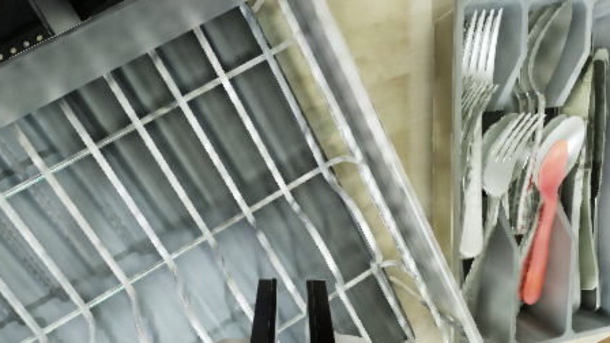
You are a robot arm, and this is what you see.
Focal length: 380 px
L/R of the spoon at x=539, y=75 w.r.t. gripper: Right
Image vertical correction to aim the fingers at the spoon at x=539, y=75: Up
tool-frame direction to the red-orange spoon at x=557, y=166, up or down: Down
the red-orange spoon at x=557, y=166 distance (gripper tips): 329 mm
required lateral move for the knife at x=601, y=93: Right
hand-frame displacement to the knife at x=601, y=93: 289 mm right, 45 mm up, 243 mm forward
